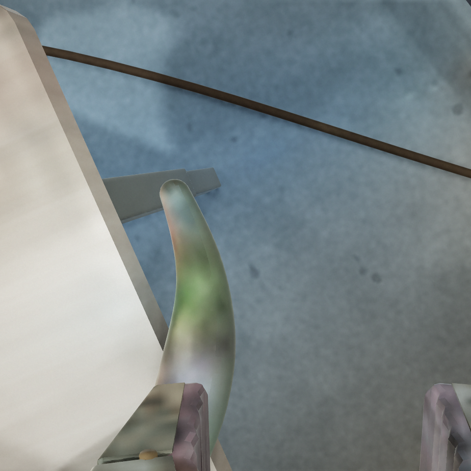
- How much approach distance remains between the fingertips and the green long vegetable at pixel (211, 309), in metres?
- Around 0.044m
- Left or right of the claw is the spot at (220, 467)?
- Left
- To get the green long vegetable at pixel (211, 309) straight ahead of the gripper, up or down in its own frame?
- Up
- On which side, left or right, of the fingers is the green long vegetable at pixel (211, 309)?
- Left
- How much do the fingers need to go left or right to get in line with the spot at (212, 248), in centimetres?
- Left: 2.9cm
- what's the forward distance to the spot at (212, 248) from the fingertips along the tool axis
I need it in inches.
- Around 2.2in
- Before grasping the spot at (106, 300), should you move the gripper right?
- No
